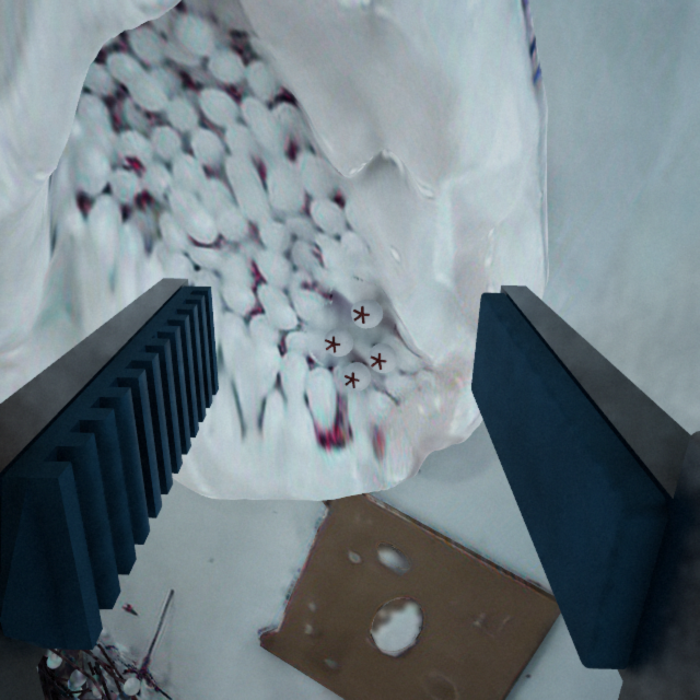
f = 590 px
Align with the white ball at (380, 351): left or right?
Right
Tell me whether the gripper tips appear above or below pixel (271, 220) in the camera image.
Below
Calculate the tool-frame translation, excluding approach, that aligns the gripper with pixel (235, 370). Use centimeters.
Left 5.7 cm, then down 8.8 cm
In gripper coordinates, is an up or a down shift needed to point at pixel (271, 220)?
Down
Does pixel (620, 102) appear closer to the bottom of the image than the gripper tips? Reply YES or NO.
NO
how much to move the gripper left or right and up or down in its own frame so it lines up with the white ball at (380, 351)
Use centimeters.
Right 1.4 cm, then down 7.6 cm
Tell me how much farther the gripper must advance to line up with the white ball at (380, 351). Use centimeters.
About 17.9 cm
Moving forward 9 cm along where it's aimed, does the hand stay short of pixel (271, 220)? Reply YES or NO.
YES
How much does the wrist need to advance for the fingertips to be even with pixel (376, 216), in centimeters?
About 16.6 cm
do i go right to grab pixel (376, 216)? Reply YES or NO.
YES
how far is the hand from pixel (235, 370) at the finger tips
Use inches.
About 8.3 in
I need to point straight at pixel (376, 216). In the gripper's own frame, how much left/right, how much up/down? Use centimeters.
Right 1.0 cm, then down 1.1 cm
